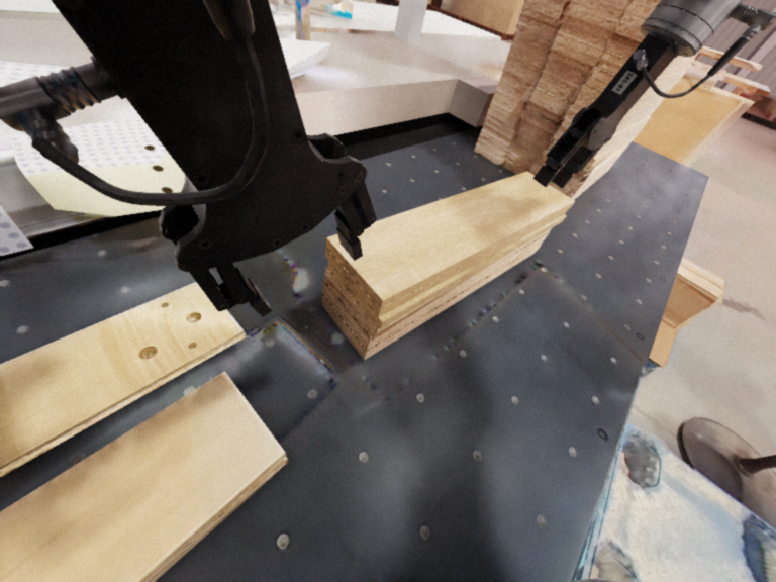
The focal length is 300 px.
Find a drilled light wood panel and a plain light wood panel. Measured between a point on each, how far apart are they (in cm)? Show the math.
Drilled light wood panel: at (58, 384), depth ≈ 25.2 cm
Plain light wood panel: at (175, 486), depth ≈ 20.6 cm
Difference in the image plane ≈ 14.3 cm
Depth difference = 25.2 − 20.6 = 4.6 cm
Total distance = √(difference in the image plane² + depth difference²) = √(14.3² + 4.6²) = 15.0 cm
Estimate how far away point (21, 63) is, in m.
0.382
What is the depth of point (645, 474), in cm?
117.4
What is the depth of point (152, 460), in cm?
21.3
